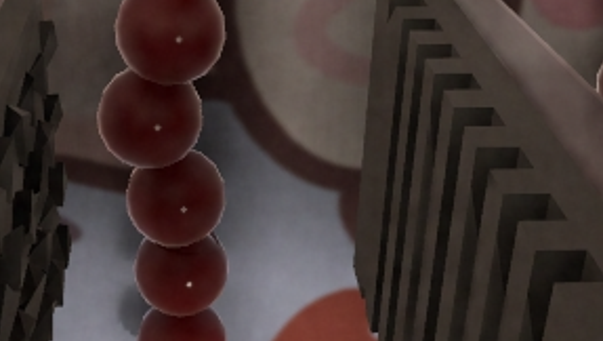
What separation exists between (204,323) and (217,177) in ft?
0.048

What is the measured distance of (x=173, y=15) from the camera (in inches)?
2.53

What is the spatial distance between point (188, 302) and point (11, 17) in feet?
0.101

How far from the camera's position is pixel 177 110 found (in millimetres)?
69

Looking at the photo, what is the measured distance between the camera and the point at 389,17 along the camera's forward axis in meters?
0.061

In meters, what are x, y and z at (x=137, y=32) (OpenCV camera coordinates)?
(-0.011, -0.010, 0.065)

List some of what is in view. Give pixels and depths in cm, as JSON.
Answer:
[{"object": "dark red bead bracelet", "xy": [179, 207], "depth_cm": 7.3}]

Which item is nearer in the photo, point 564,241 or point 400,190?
point 564,241

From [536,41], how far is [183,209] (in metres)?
0.031

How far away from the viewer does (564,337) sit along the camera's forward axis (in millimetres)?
34

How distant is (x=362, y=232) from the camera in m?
0.072

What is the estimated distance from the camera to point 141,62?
0.066 m

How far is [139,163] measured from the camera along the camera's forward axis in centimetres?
7.0

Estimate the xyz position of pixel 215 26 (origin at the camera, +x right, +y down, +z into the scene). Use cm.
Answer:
(-0.6, -1.0, 6.6)

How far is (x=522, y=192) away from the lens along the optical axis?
1.58 inches
